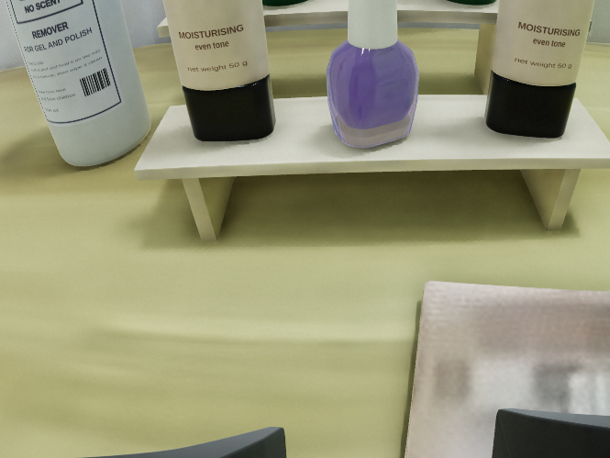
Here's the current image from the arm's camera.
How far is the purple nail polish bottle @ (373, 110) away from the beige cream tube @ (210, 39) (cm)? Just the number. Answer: 6.1
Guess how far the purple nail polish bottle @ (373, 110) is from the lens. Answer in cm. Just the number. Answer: 15.6
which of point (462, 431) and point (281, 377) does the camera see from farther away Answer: point (281, 377)
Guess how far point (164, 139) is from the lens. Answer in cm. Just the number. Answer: 18.9
